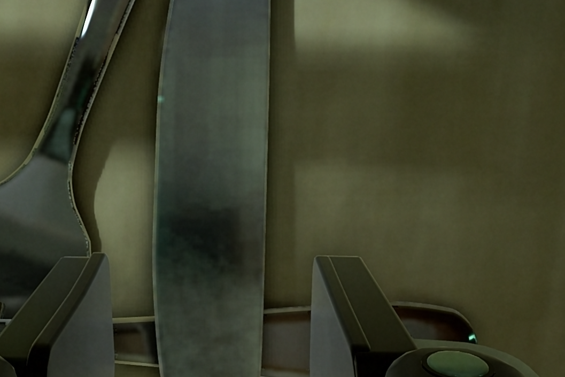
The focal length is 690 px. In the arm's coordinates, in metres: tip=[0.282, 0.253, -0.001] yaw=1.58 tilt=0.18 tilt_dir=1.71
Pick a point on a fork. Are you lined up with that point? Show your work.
Fork: pixel (43, 218)
Where the gripper would land: (189, 275)
Offset right in the image ~ -0.027 m
Offset up in the image ~ 0.010 m
Image right, in the arm's axes = (cos(yaw), sin(yaw)) = (cos(1.58), sin(1.58)) = (-0.009, 1.000)
Image up, in the arm's axes = (-sin(yaw), cos(yaw)) = (-1.000, -0.009)
Move = offset right * image right + offset up * image up = -0.027 * (-0.009, 1.000) + 0.010 * (-1.000, -0.009) = (-0.010, -0.027) m
Goal = tip + move = (0.282, 0.253) + (-0.010, -0.027) = (0.272, 0.226) m
Distance to move = sqrt((-0.010)**2 + (-0.027)**2) = 0.029 m
Lined up (within 0.02 m)? 0.029 >= 0.02, so no
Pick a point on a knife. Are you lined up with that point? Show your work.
Knife: pixel (221, 298)
Where the gripper would land: (189, 275)
Offset right in the image ~ 0.006 m
Offset up in the image ~ -0.005 m
Image right, in the arm's axes = (cos(yaw), sin(yaw)) = (cos(1.58), sin(1.58)) = (-0.009, 1.000)
Image up, in the arm's axes = (-sin(yaw), cos(yaw)) = (-1.000, -0.009)
Move = offset right * image right + offset up * image up = 0.006 * (-0.009, 1.000) + (-0.005) * (-1.000, -0.009) = (0.005, 0.006) m
Goal = tip + move = (0.282, 0.253) + (0.005, 0.006) = (0.287, 0.259) m
Distance to move = sqrt(0.005**2 + 0.006**2) = 0.008 m
Lined up (within 0.02 m)? 0.008 < 0.02, so yes
